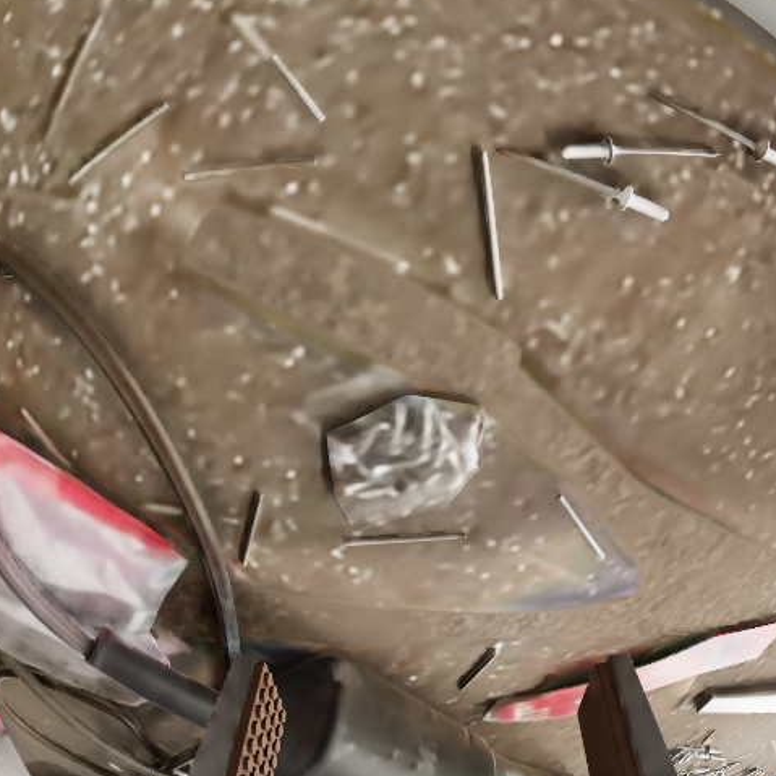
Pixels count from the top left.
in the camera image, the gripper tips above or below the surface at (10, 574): below
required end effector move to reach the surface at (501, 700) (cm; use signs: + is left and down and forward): -3.0, 10.1, 5.4
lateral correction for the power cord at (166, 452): left
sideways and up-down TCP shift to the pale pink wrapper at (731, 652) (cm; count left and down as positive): -13.0, 7.7
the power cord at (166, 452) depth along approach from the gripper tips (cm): 4.5
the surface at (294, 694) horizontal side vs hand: left
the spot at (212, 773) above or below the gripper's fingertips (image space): below
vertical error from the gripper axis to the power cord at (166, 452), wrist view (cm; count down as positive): -2.7
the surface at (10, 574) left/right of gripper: left
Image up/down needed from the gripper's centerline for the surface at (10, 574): up
